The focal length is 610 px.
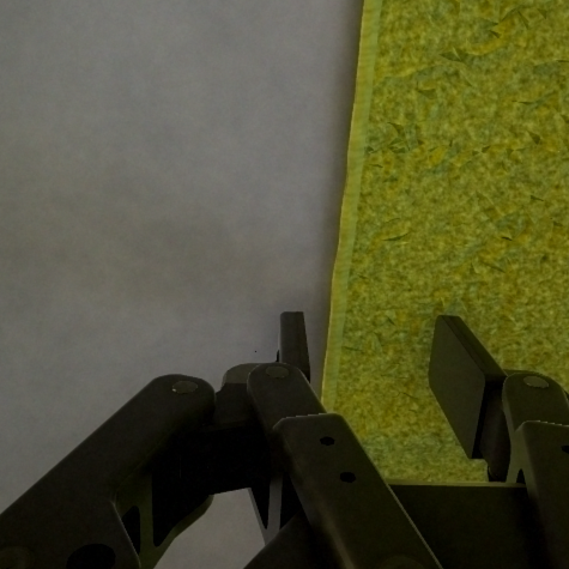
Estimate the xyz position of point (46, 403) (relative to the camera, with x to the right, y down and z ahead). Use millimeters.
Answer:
(-77, 38, 196)

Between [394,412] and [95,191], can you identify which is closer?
[95,191]

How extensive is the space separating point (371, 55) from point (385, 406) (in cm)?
10.6

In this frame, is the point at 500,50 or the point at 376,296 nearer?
the point at 500,50

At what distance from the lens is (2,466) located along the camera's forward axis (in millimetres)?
204

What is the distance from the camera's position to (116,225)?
0.18 m

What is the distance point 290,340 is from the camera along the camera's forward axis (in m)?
0.15

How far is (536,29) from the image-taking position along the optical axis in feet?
0.52

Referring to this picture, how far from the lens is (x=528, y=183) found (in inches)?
6.78

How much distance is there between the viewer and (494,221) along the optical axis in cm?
17.5

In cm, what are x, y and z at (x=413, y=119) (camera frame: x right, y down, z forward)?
(3.5, -4.5, 16.5)

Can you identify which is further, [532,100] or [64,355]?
[64,355]

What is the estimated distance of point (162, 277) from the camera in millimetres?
182

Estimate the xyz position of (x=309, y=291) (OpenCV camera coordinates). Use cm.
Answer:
(0.8, 0.2, 18.5)

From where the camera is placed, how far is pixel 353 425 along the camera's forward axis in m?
0.20

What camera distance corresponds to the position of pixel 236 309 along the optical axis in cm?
18.7

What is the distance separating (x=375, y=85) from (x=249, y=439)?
3.85 inches

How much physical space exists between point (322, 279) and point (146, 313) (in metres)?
0.06

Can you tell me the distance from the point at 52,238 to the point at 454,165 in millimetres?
117

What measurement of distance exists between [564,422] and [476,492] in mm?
27

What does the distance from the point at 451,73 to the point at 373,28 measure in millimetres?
24
